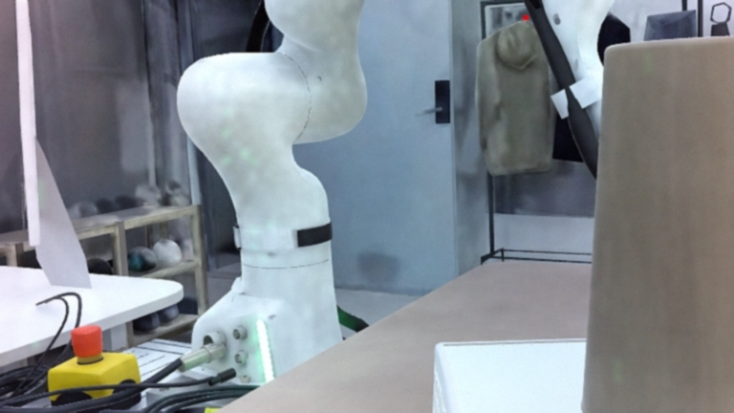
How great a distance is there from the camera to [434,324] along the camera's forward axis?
80.6 cm

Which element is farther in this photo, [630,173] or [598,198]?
[598,198]

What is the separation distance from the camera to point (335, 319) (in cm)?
102.8

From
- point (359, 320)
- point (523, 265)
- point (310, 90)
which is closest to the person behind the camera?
point (310, 90)

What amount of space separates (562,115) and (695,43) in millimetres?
474

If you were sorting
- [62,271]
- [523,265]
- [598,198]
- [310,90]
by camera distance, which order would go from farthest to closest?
[62,271]
[523,265]
[310,90]
[598,198]

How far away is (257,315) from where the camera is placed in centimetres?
98.0

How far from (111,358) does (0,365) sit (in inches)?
6.10

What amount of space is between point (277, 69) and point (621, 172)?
65.5 centimetres

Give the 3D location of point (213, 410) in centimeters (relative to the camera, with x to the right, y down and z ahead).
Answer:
(-16.3, 21.6, 89.2)

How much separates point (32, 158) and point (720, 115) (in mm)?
969

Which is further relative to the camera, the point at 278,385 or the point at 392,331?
the point at 392,331

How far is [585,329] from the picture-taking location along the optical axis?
767mm

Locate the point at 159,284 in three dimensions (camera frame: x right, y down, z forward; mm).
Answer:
(-347, 130, 1404)

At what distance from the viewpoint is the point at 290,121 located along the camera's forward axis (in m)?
0.95

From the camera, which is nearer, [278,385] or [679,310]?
[679,310]

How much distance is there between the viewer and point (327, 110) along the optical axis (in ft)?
3.25

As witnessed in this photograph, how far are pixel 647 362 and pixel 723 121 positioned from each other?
97mm

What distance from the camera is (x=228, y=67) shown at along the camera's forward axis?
901 mm

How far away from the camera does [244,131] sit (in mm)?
906

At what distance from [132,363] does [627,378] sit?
804mm

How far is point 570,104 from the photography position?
77.3 cm

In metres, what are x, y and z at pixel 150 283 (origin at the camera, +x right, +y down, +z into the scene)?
(-0.364, 0.129, 1.415)
